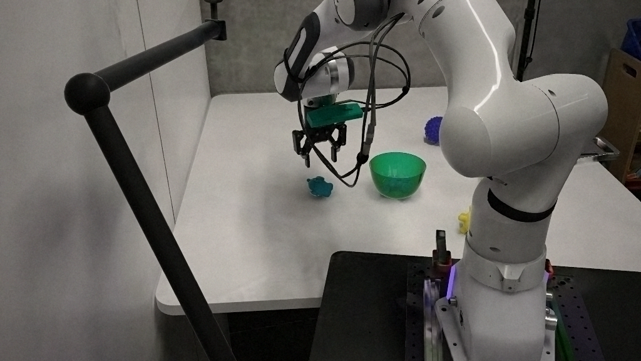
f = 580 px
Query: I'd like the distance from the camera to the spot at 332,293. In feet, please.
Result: 3.5 feet.
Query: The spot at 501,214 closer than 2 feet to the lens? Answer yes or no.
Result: No.
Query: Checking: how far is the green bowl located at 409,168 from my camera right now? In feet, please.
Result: 5.2 feet.
